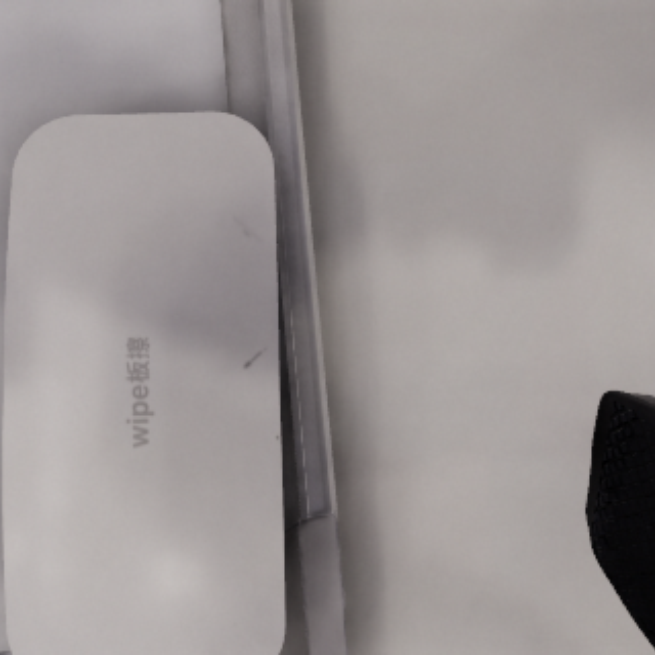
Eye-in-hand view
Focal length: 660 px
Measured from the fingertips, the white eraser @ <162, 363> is 49 mm away.
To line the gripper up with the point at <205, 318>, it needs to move 8 mm left.
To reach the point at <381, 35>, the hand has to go right.
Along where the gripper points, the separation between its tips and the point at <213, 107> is 104 mm.
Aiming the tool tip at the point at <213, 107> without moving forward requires 9 mm left and 44 mm up.
